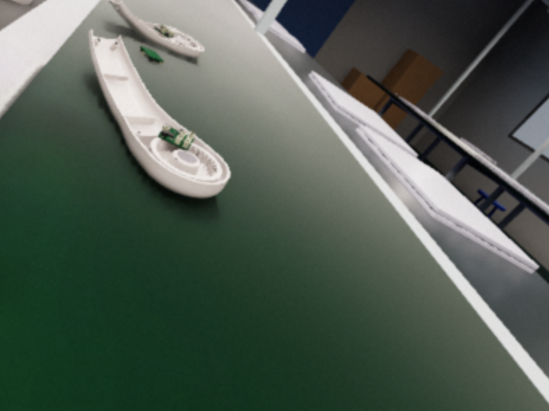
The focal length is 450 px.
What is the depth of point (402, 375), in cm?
27.0
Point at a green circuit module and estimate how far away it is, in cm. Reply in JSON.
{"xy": [178, 138], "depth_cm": 30.8}
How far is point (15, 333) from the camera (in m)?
0.15
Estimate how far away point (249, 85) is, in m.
0.73
